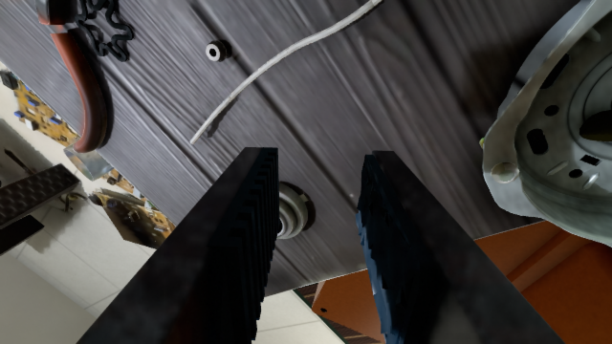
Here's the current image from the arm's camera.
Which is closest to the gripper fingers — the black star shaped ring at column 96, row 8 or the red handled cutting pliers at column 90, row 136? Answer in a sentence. In the comparison of the black star shaped ring at column 96, row 8 and the red handled cutting pliers at column 90, row 136, the gripper's nearest is the black star shaped ring.
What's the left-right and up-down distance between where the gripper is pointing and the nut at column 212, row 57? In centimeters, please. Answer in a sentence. Before approaching the nut at column 212, row 57, the arm must first move 4.8 cm left and 3.3 cm up.
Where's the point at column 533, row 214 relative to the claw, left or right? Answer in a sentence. The side of the gripper that the point at column 533, row 214 is on is the right.
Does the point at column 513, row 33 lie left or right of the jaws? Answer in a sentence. In this image, the point at column 513, row 33 sits on the gripper's right.
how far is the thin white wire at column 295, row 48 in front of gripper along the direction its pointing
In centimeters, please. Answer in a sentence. Projected onto the approach axis, the distance from the fingertips to the thin white wire at column 295, row 48 comes to 5.5 cm.
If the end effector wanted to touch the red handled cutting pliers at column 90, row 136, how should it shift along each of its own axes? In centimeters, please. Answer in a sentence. Measured from the fingertips in the tool frame, the red handled cutting pliers at column 90, row 136 lies 14.1 cm left, 1.2 cm down and 9.0 cm forward.
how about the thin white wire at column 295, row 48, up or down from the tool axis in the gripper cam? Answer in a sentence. In image space, the end effector points at the thin white wire at column 295, row 48 after moving up.
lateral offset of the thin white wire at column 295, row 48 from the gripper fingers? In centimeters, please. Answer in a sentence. For the fingers to line up with the thin white wire at column 295, row 48, the hand should shift 0.9 cm left.
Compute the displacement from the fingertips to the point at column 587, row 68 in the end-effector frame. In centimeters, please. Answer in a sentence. Along the gripper's own axes, the point at column 587, row 68 is offset from the fingertips by 8.4 cm right, 3.1 cm up and 2.5 cm forward.
